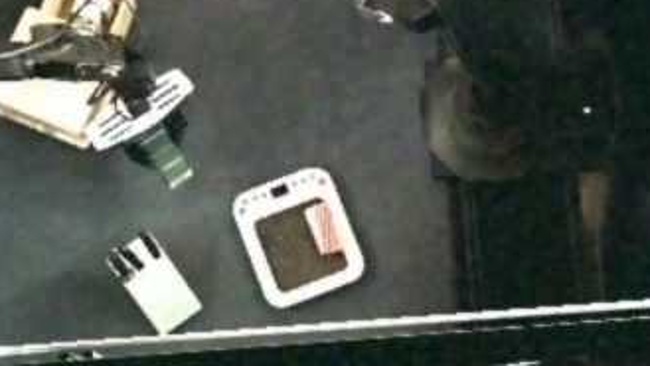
Measure the width of the toy stove @ (281, 220) from the image.
A: 0.16 metres
B: 0.29 metres
A
Distance of the toy stove @ (281, 220) from the lens?
A: 3.39 metres
B: 2.06 metres
B
